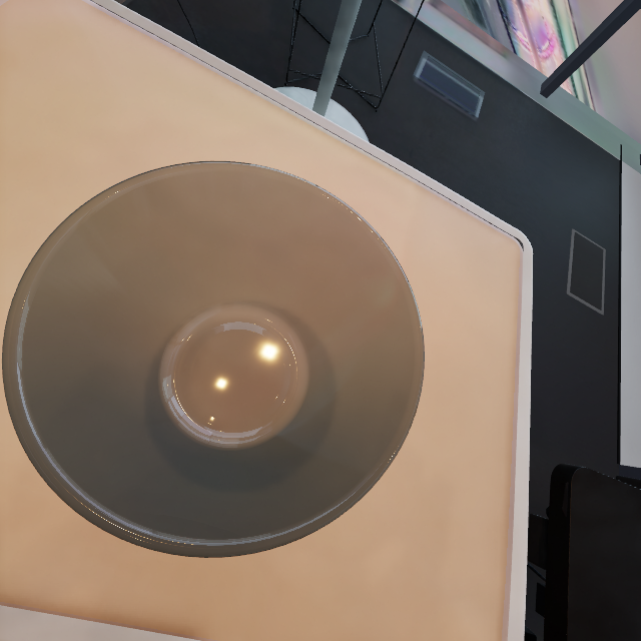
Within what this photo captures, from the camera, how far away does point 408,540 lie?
5.14 inches

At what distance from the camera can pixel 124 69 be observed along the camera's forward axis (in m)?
0.158

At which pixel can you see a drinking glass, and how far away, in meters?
[239,406], 0.116 meters

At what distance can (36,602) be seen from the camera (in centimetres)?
9.4

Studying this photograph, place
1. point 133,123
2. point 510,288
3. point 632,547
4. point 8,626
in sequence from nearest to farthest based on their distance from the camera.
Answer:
point 8,626 → point 133,123 → point 510,288 → point 632,547

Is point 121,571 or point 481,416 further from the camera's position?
point 481,416

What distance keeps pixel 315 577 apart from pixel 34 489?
0.106 metres

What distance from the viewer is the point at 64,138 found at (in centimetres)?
13.7

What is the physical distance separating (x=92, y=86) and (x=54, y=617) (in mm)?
221

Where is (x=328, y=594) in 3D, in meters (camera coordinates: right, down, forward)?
(0.003, 0.108, 0.116)

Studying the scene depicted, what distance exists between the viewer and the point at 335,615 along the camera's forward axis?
0.379 ft

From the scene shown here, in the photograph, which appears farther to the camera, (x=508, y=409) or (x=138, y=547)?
(x=508, y=409)

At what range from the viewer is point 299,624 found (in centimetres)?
11.2

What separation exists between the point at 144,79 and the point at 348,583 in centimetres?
26.3

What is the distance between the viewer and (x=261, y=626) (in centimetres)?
10.8

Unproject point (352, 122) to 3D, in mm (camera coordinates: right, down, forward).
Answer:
(149, -937, 1398)

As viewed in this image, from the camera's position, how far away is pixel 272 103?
187 mm

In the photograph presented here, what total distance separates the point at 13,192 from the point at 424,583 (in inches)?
9.51
